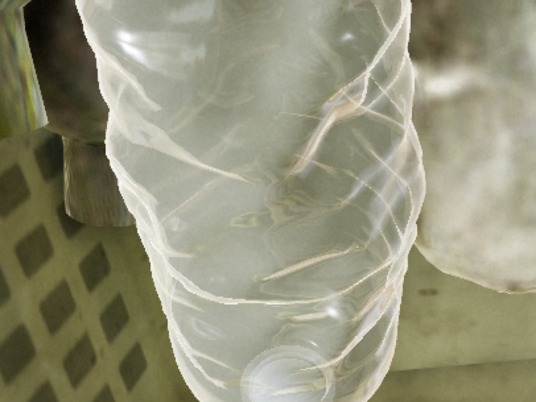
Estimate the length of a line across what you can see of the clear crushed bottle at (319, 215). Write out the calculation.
True size ≈ 7.2 cm
Endpoints: (137, 230), (420, 207)
Apparent size = sqrt((420 - 137)^2 + (230 - 207)^2) = 284 px
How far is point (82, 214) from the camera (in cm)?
28.2
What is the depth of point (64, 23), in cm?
23.8
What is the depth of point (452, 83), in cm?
23.5
